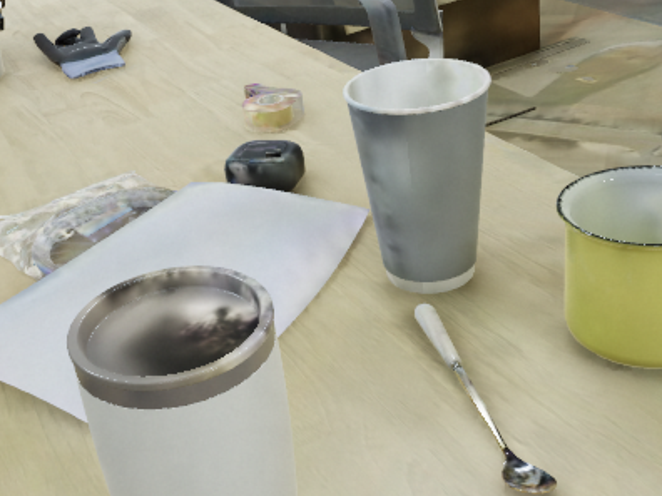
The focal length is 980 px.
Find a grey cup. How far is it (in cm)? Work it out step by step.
Pixel: (423, 241)
Edges: (400, 288), (419, 58)
Size in pixels = √((419 − 400)² + (288 − 58)²) = 231 px
Real size ≈ 15.4 cm
Distance from the camera = focal length × real size / size in pixels = 980 × 15.4 / 231 = 65.3 cm
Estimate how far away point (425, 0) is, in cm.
172.0
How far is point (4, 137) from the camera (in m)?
1.063
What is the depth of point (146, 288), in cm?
41.0
